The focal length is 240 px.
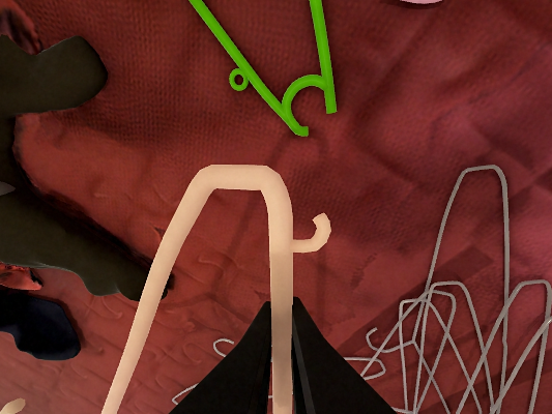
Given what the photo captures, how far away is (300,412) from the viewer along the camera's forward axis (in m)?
0.078

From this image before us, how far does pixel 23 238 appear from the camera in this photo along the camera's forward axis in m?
0.259

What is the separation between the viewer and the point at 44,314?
1.231ft

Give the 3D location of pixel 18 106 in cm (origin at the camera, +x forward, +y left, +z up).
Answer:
(22.6, 24.9, 9.7)

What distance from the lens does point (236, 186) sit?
8.4 centimetres

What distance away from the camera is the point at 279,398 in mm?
103

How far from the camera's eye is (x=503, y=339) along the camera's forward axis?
250mm

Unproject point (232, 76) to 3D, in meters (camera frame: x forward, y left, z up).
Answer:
(0.192, 0.035, 0.104)

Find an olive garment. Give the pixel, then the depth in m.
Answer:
(13,76), 0.222 m

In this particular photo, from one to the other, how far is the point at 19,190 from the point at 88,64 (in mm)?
184

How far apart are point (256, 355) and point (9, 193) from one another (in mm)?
357

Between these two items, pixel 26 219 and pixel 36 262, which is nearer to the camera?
pixel 26 219

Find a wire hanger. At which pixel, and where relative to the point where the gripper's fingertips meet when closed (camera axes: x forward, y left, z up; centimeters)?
(494, 328), offset (12.9, -20.3, -6.9)

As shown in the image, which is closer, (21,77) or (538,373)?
(21,77)

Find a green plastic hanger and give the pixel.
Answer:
(324, 52)

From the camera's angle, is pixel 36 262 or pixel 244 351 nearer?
pixel 244 351

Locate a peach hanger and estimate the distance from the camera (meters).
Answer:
(149, 302), 0.107 meters

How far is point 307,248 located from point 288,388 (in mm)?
64

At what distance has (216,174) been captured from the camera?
0.274 feet

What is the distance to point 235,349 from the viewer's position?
68 millimetres

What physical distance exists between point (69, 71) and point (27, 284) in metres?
0.334
